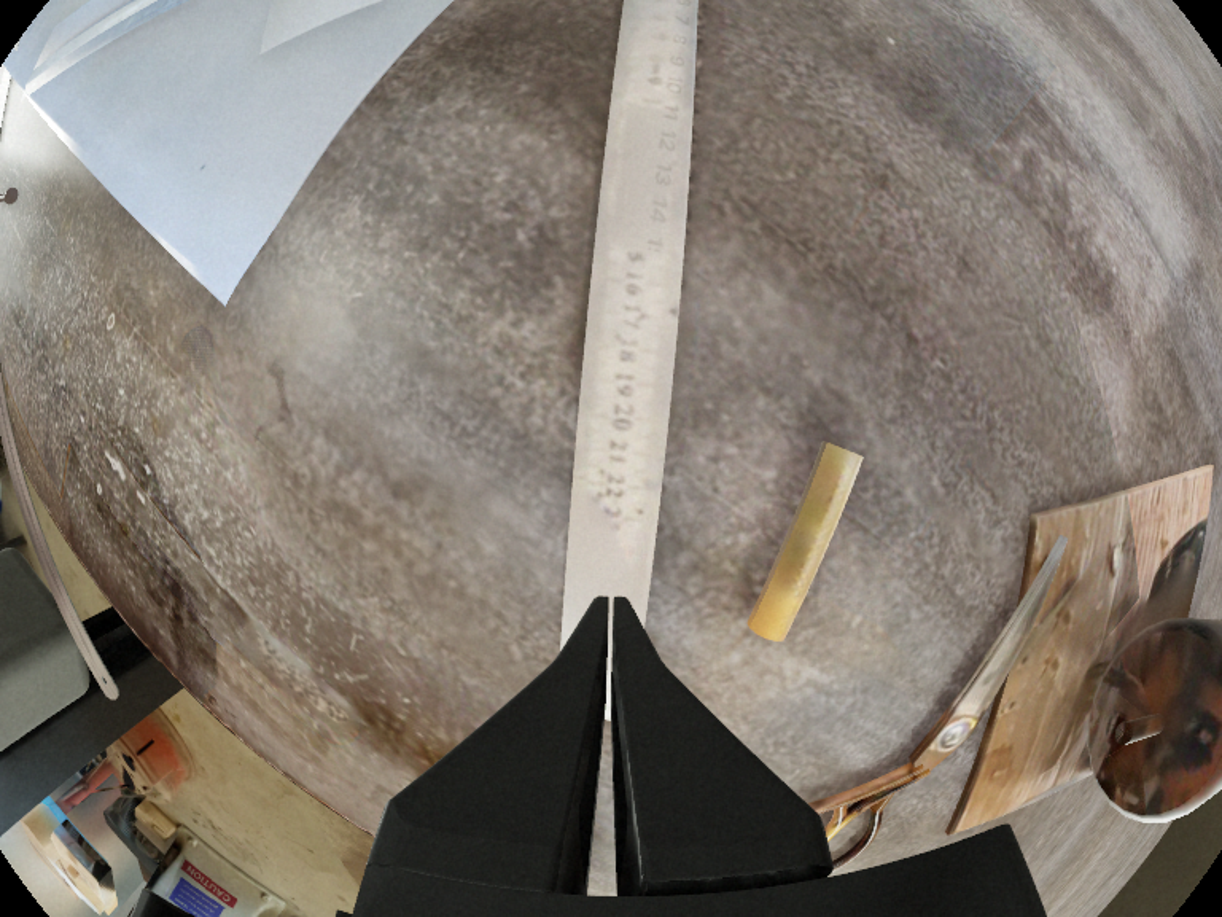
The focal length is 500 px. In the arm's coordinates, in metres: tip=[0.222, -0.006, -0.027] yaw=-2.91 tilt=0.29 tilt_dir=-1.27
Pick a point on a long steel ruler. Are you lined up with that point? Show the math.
Long steel ruler: pixel (69, 612)
Going straight down, the gripper lands at: (615, 559)
Error right in the image ≈ -0.355 m
Error up in the image ≈ -0.082 m
Image right, in the arm's axes = (cos(yaw), sin(yaw)) = (cos(-2.91), sin(-2.91)) = (-0.973, -0.230)
Image up, in the arm's axes = (-sin(yaw), cos(yaw)) = (0.230, -0.973)
Move = error right × image right + error up × image up = -0.355 × (-0.973, -0.230) + (-0.082) × (0.230, -0.973) = (0.327, 0.161) m
New position = tip + move = (0.222, -0.006) + (0.327, 0.161) = (0.549, 0.155) m
Distance to move = √(0.327² + 0.161²) = 0.364 m
Lined up (within 0.02 m)? 0.364 ≥ 0.02, so no
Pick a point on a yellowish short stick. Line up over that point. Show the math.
Yellowish short stick: pixel (817, 524)
Going straight down, the gripper lands at: (615, 559)
Error right in the image ≈ 0.058 m
Error up in the image ≈ 0.015 m
Image right, in the arm's axes = (cos(yaw), sin(yaw)) = (cos(-2.91), sin(-2.91)) = (-0.973, -0.230)
Image up, in the arm's axes = (-sin(yaw), cos(yaw)) = (0.230, -0.973)
Move = error right × image right + error up × image up = 0.058 × (-0.973, -0.230) + 0.015 × (0.230, -0.973) = (-0.053, -0.028) m
New position = tip + move = (0.222, -0.006) + (-0.053, -0.028) = (0.169, -0.034) m
Distance to move = √((-0.053)² + (-0.028)²) = 0.060 m
Lined up already (within 0.02 m)? 0.060 ≥ 0.02, so no
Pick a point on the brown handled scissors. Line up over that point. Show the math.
Brown handled scissors: pixel (990, 682)
Going straight down, the gripper lands at: (615, 559)
Error right in the image ≈ 0.155 m
Error up in the image ≈ -0.055 m
Image right, in the arm's axes = (cos(yaw), sin(yaw)) = (cos(-2.91), sin(-2.91)) = (-0.973, -0.230)
Image up, in the arm's axes = (-sin(yaw), cos(yaw)) = (0.230, -0.973)
Move = error right × image right + error up × image up = 0.155 × (-0.973, -0.230) + (-0.055) × (0.230, -0.973) = (-0.163, 0.018) m
New position = tip + move = (0.222, -0.006) + (-0.163, 0.018) = (0.059, 0.012) m
Distance to move = √((-0.163)² + 0.018²) = 0.164 m
Lined up already (within 0.02 m)? 0.164 ≥ 0.02, so no
